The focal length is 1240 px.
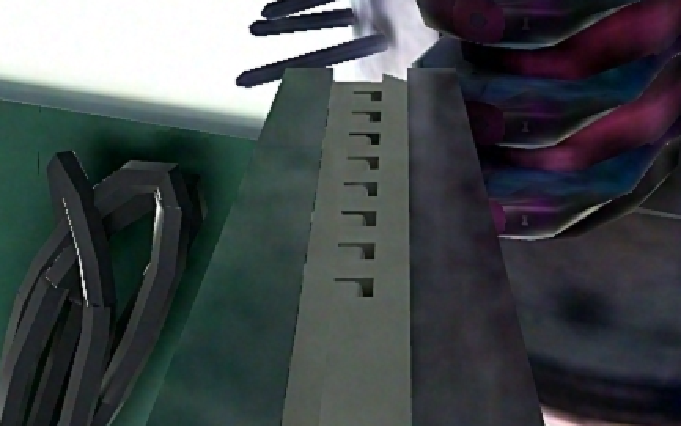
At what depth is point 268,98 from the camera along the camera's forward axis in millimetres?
204

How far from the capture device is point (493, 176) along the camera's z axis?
101mm

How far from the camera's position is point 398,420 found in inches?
2.01

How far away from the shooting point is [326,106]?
8.5 centimetres

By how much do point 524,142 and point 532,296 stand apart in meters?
0.041

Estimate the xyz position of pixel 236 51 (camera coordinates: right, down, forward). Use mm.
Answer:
(-17, -26, 203)

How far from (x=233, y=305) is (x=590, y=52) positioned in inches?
1.98

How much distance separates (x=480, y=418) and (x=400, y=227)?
19 mm

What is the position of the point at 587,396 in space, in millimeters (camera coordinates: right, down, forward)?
(28, 21, 139)

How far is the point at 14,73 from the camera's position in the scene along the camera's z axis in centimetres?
22.8

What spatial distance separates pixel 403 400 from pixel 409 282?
1.1 cm

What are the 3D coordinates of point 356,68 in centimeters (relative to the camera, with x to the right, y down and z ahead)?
(0.2, -1.7, 14.2)

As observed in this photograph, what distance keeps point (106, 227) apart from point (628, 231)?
0.415 ft

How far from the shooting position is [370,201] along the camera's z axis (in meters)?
0.071

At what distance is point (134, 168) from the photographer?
0.712 ft

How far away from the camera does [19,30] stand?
0.223 m

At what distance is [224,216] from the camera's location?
0.229 meters
